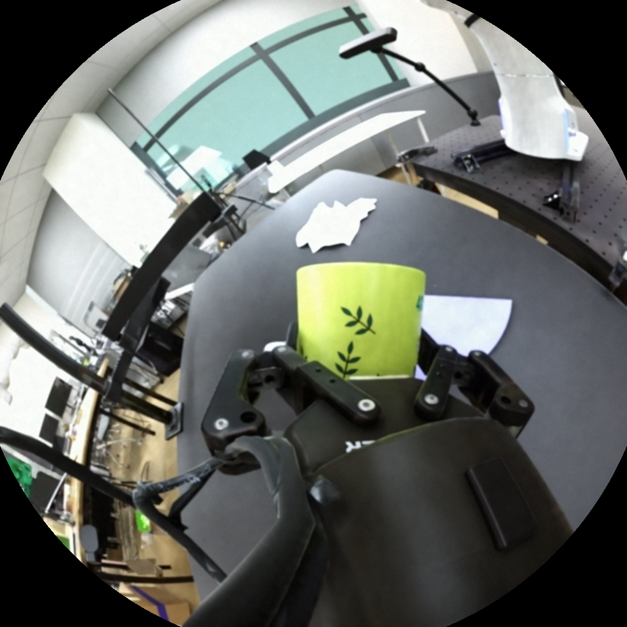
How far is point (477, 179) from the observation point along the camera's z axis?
0.999 feet

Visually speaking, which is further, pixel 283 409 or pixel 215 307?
pixel 215 307

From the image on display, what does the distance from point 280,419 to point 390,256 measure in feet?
0.94

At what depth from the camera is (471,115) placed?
1.317 ft

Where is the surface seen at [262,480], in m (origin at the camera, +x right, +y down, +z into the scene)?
(-0.064, 0.210, 0.237)

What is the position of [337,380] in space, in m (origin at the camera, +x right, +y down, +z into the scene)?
(0.010, 0.027, 0.090)

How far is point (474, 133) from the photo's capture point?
15.80 inches

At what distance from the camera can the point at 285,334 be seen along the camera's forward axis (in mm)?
373

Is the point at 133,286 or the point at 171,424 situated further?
the point at 171,424

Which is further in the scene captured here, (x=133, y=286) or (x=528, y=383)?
(x=133, y=286)

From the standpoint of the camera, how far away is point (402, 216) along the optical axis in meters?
0.38

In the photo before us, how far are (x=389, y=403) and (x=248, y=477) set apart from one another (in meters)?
0.27

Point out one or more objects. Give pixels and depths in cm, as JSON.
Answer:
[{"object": "crumpled white sheet", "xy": [331, 225], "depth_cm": 44.1}, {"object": "black pole", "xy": [60, 356], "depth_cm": 22.4}]

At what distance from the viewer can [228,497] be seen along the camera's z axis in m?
0.24

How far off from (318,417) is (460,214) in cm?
38.7

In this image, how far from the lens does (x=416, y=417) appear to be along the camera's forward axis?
76 millimetres

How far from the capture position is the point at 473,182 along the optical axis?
310 millimetres

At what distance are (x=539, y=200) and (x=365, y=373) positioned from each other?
389mm
